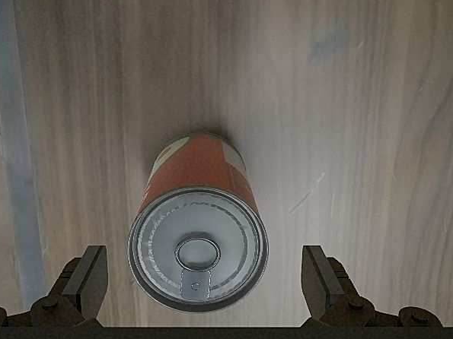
(1) How far to go forward till I'm level with the spot at pixel (115, 134) (cm)? Tell me briefly.
Solution: About 10.6 centimetres along the axis.
(2) How far to go forward till I'm level with the spot at pixel (396, 201) (cm)? Tell me briefly.
Solution: About 10.9 centimetres along the axis.
(3) How far to go forward till I'm level with the spot at pixel (243, 130) (cm)? Tell me briefly.
Solution: About 10.7 centimetres along the axis.
